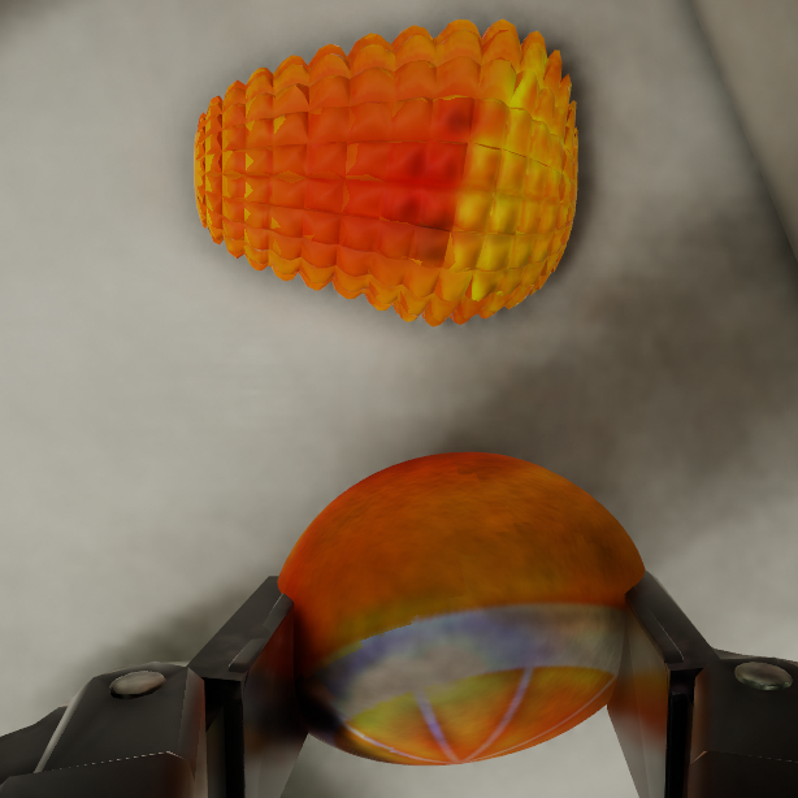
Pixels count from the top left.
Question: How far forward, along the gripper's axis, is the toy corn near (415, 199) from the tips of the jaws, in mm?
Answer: roughly 13 millimeters

